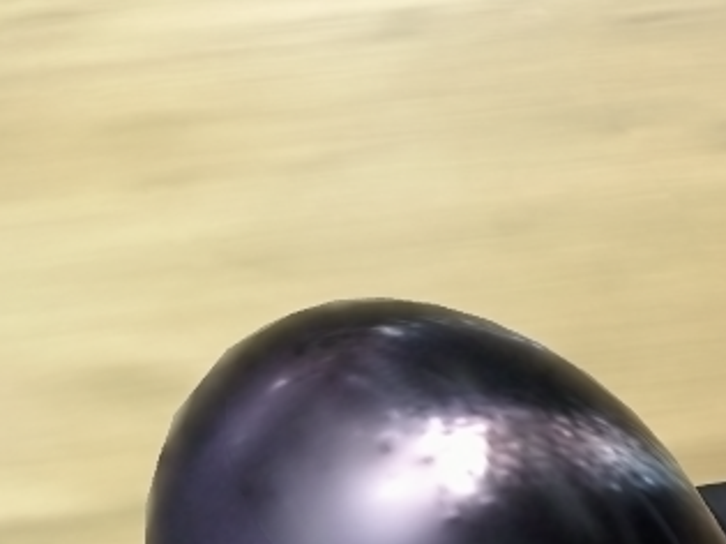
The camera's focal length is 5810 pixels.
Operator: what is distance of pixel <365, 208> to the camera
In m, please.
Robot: 0.819
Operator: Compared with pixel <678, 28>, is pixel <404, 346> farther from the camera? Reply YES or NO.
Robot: NO
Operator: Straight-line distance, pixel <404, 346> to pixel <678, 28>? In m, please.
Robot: 0.279
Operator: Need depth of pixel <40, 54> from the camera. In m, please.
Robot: 0.847
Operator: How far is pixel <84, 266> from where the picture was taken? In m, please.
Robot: 0.800
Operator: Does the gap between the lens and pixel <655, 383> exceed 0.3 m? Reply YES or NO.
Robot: YES
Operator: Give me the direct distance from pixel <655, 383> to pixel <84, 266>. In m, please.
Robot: 0.080
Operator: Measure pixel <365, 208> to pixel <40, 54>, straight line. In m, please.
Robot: 0.059
